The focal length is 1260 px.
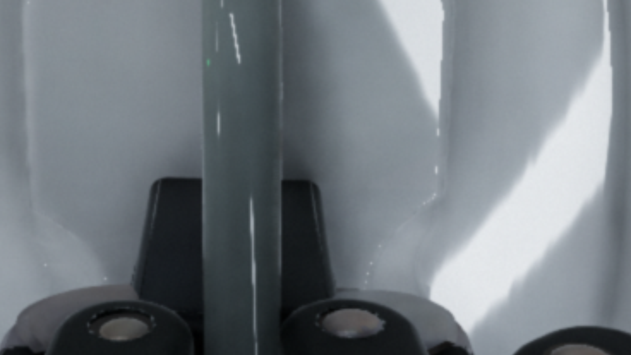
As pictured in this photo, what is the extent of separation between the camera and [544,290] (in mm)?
171

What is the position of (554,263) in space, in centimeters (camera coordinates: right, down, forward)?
(3.1, 1.1, 16.9)

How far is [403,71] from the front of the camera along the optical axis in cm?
14.8

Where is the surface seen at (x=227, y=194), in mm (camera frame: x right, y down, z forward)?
(-8, 1, 108)

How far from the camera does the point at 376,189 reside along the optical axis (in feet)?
0.503

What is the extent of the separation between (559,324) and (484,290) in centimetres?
1.2

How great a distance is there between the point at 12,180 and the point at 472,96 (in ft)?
0.190

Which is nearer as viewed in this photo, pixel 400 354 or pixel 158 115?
pixel 400 354

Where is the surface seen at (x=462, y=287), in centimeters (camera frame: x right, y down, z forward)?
(1.9, 1.4, 16.9)

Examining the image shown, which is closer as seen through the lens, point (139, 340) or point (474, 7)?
point (139, 340)

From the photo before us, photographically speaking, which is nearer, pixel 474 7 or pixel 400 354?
pixel 400 354

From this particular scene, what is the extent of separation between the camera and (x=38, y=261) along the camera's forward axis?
0.519 feet

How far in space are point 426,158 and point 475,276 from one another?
0.023 m

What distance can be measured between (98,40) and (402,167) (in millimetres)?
39

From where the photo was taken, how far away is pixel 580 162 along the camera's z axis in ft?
0.539

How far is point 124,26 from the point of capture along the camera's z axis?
5.56 inches

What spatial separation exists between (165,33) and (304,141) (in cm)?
2.1

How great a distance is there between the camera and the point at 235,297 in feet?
0.364

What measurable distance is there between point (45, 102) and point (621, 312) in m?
0.080

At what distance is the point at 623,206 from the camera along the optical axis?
0.166 meters

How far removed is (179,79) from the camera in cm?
14.4
